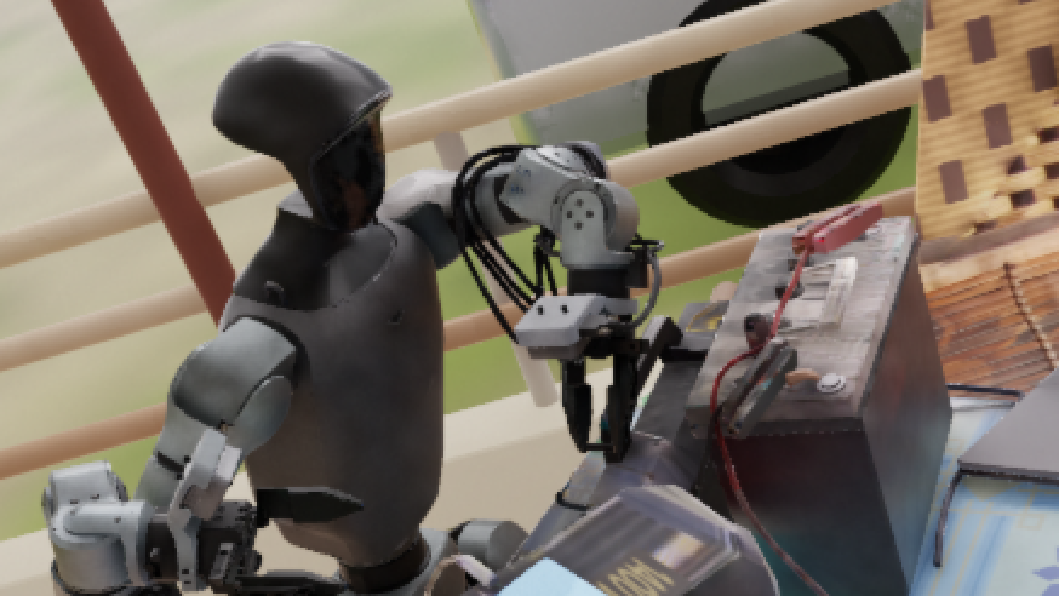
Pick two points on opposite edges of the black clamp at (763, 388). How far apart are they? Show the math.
Physical size ≈ 7.4 cm
Edge pixels: (725, 423), (797, 358)
Size in pixels = √((797 - 725)² + (423 - 358)²) = 97 px
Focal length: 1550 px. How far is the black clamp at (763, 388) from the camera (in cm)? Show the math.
Depth = focal length × physical size / size in pixels = 1550 × 7.4 / 97 = 118.2 cm
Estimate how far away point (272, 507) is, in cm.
114.7
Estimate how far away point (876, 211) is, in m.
1.30
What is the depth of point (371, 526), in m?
1.42
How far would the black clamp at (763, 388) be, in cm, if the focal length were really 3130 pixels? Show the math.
Depth = focal length × physical size / size in pixels = 3130 × 7.4 / 97 = 238.8 cm
